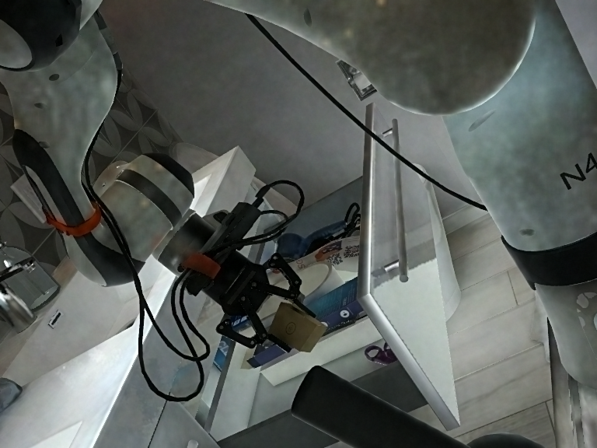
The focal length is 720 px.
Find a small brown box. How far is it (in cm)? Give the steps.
Location: (304, 334)
Edge pixels: (286, 344), (305, 313)
Span in the image = √((305 − 286)² + (344 − 313)²) = 36 px
Physical span ≈ 5.0 cm
Distance from the camera = focal length × physical span / span in the image = 720 × 5.0 / 36 = 100.0 cm
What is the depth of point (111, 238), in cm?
85.4
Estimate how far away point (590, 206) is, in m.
0.505
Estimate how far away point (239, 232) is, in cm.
93.3
